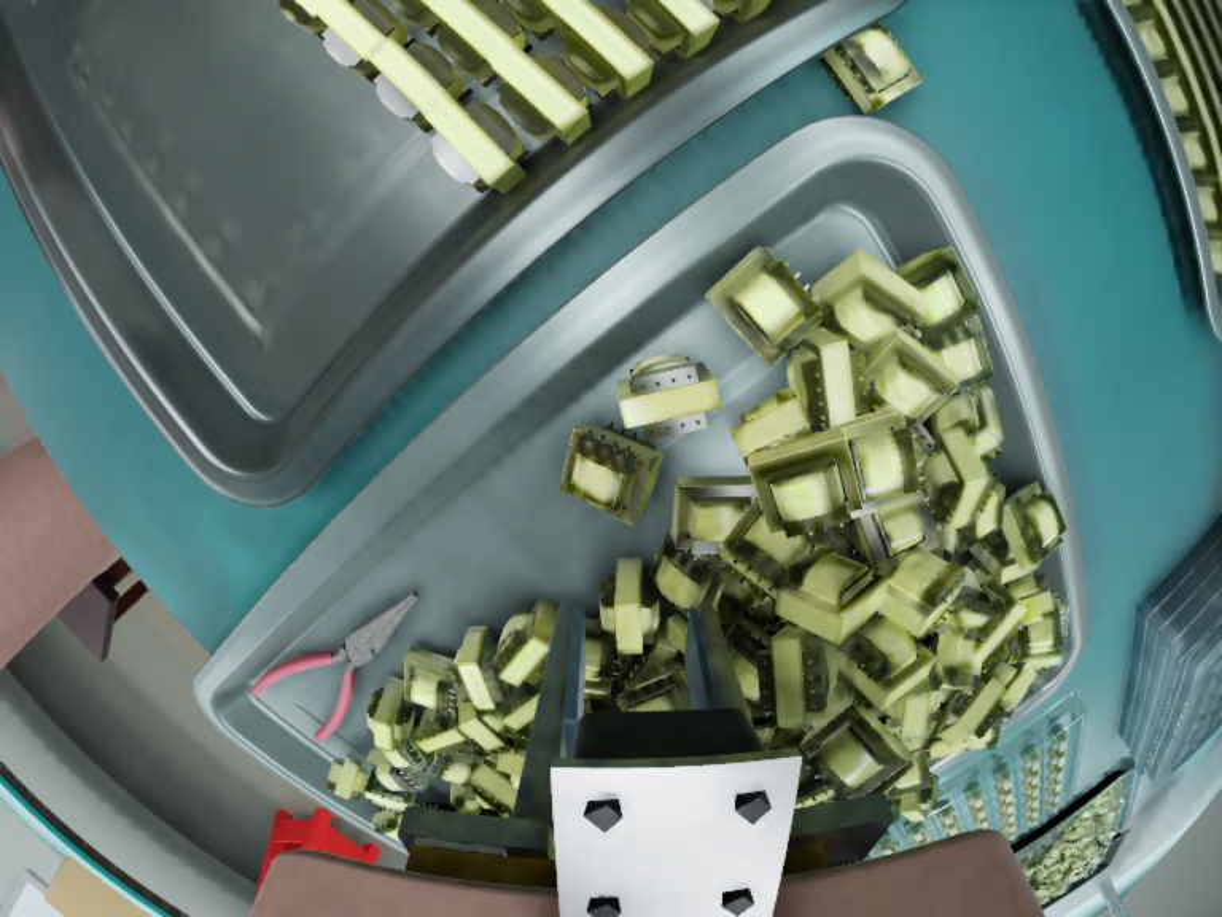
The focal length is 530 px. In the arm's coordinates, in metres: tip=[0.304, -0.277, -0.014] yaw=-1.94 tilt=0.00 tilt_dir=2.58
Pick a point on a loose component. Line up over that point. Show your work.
Loose component: at (627, 596)
Spot straight below the gripper: (634, 623)
Offset right in the image ≈ -0.003 m
Offset up in the image ≈ 0.007 m
Image right, in the arm's axes = (cos(yaw), sin(yaw)) = (cos(-1.94), sin(-1.94)) = (-0.361, -0.933)
Image up, in the arm's axes = (-sin(yaw), cos(yaw)) = (0.933, -0.361)
Move = offset right × image right + offset up × image up = -0.003 × (-0.361, -0.933) + 0.007 × (0.933, -0.361) = (0.008, 0.000) m
Goal = tip + move = (0.304, -0.277) + (0.008, 0.000) = (0.312, -0.277) m
Distance to move = √(0.008² + 0.000²) = 0.008 m
Already lined up (within 0.02 m)? 0.008 < 0.02, so yes
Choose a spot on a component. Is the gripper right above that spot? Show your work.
Component: at (411, 89)
Spot straight below the gripper: (634, 623)
Offset right in the image ≈ -0.056 m
Offset up in the image ≈ 0.149 m
Image right, in the arm's axes = (cos(yaw), sin(yaw)) = (cos(-1.94), sin(-1.94)) = (-0.361, -0.933)
Image up, in the arm's axes = (-sin(yaw), cos(yaw)) = (0.933, -0.361)
Move = offset right × image right + offset up × image up = -0.056 × (-0.361, -0.933) + 0.149 × (0.933, -0.361) = (0.159, -0.002) m
Goal = tip + move = (0.304, -0.277) + (0.159, -0.002) = (0.463, -0.279) m
Distance to move = √(0.159² + (-0.002)²) = 0.159 m
Lined up (within 0.02 m)? 0.159 ≥ 0.02, so no
